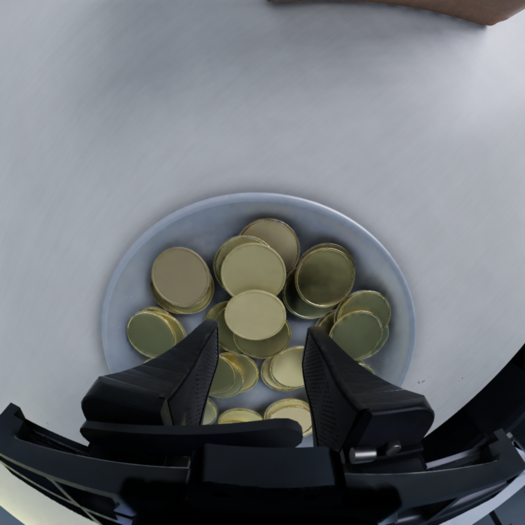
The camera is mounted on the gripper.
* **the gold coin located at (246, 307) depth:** 0.14 metres.
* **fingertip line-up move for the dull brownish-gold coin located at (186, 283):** 0.04 metres to the left, 0.02 metres up.
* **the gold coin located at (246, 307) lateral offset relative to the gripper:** 0.01 metres to the left.
